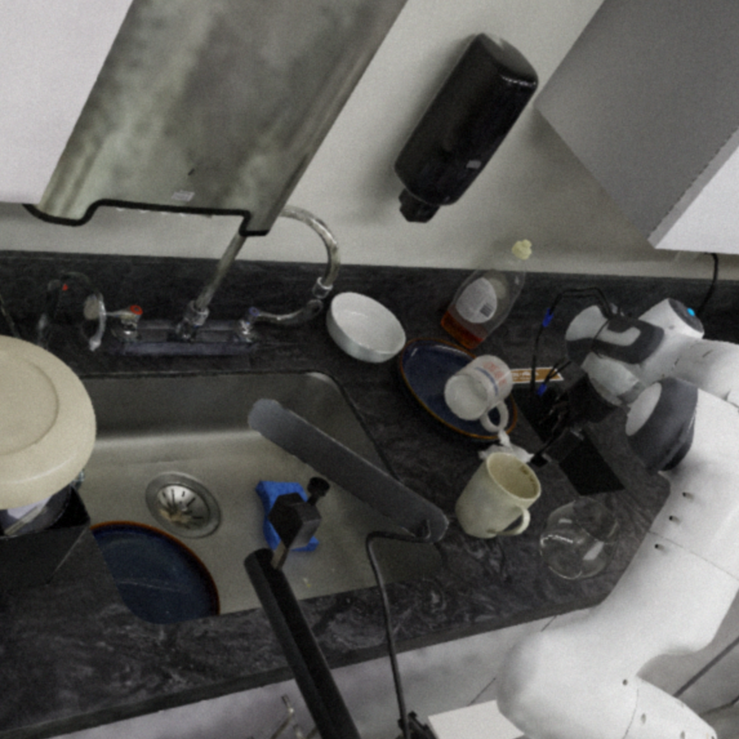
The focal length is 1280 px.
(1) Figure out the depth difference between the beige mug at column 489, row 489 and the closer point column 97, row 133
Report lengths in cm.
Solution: 52
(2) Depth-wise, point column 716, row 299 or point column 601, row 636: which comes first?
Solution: point column 601, row 636
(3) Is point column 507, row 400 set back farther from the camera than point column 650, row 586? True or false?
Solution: True.
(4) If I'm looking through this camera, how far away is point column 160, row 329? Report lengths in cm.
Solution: 185
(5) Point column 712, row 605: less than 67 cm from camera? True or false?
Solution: False.
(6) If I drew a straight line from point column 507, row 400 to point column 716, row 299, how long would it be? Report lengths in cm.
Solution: 90
